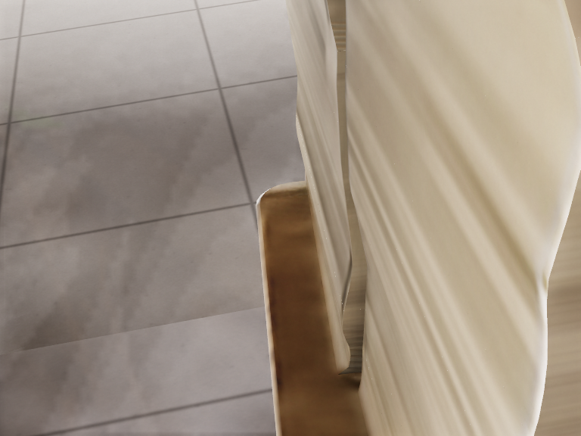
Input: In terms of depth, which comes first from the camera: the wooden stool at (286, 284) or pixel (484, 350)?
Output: pixel (484, 350)
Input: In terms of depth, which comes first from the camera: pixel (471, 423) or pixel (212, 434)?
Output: pixel (471, 423)
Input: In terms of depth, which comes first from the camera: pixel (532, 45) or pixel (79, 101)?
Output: pixel (532, 45)
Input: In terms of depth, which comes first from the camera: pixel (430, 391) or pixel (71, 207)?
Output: pixel (430, 391)
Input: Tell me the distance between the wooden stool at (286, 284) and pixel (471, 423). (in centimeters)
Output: 25.7 centimeters
